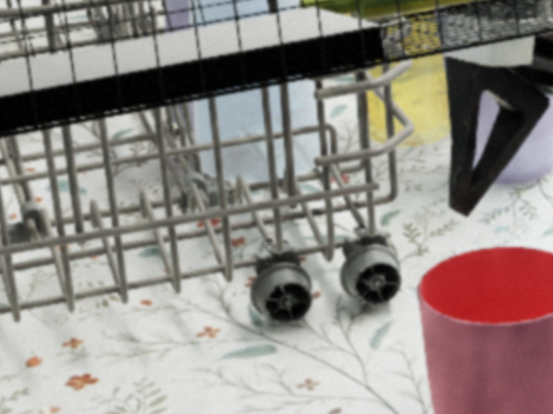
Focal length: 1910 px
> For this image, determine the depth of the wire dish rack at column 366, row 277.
Around 1076 mm
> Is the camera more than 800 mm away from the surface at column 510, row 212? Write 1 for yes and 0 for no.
1
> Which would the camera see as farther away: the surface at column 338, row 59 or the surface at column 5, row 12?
The surface at column 5, row 12
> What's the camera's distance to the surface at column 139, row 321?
Around 1100 mm
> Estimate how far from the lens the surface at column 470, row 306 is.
Around 916 mm
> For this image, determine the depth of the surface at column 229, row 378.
Around 1030 mm
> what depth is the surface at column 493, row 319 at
Around 922 mm
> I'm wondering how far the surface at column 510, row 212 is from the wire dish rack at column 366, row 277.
Around 146 mm
